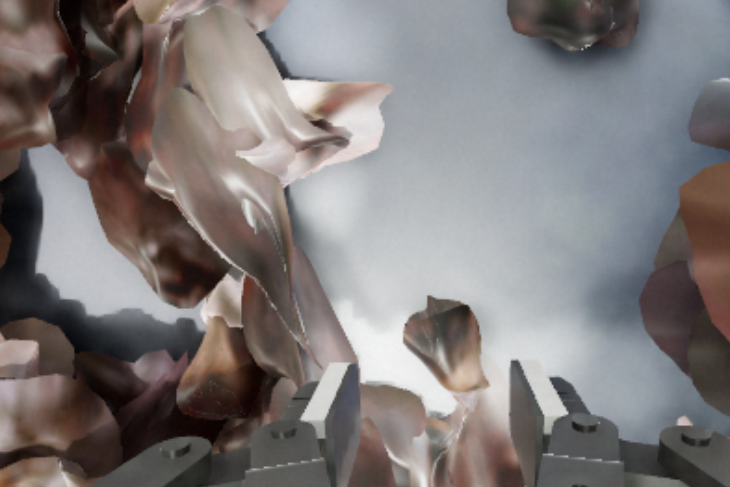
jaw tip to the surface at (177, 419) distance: 4.0 inches.
